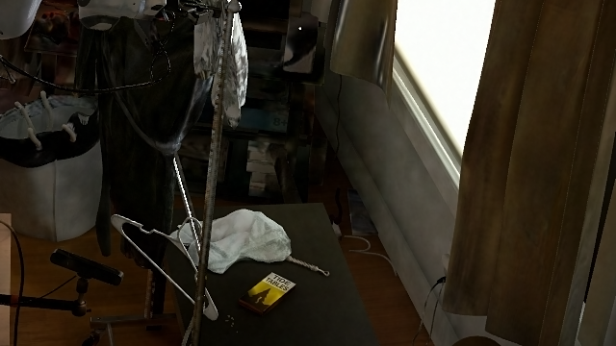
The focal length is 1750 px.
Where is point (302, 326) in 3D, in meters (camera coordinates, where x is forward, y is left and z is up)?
(5.118, 0.016, -0.450)

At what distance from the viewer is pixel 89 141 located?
6.043m

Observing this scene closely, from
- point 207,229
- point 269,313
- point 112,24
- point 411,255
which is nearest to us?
point 112,24

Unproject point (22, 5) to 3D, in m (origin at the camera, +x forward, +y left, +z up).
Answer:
(4.186, 0.684, 0.403)

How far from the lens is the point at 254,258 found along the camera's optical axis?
17.565 feet

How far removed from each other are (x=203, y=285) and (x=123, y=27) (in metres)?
0.830

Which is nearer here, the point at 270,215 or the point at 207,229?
the point at 207,229

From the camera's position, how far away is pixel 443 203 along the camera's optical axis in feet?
18.646

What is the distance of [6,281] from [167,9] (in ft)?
3.282

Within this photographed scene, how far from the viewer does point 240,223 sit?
540.7 cm

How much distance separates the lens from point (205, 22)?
429.2 centimetres

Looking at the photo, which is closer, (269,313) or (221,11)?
(221,11)

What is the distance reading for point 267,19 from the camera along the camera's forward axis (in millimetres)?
6179

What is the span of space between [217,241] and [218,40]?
772 mm

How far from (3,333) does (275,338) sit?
88.6 cm

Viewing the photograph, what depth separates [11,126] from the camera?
19.799ft

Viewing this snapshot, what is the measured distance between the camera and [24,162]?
5919 mm
